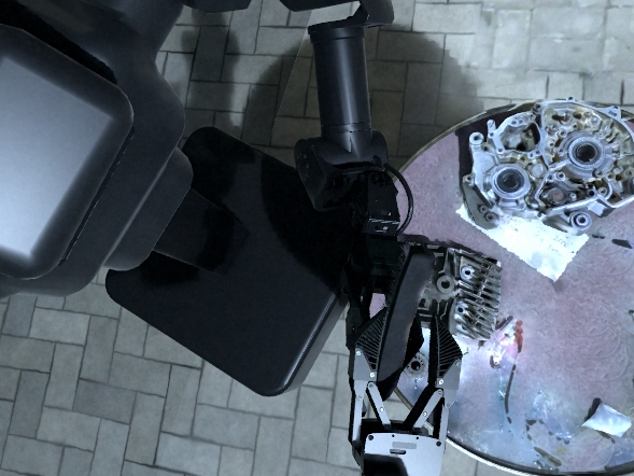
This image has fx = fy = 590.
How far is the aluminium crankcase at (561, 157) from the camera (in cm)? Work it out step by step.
True size: about 19.8 cm
Edges: (557, 229), (565, 100)
Size in pixels = sqrt((565 - 557)^2 + (229 - 100)^2) = 129 px
Distance = focal length * true size / size in pixels = 590 * 19.8 / 129 = 90.6 cm
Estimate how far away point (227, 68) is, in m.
2.09
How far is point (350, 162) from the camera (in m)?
0.85
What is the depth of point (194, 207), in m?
1.25
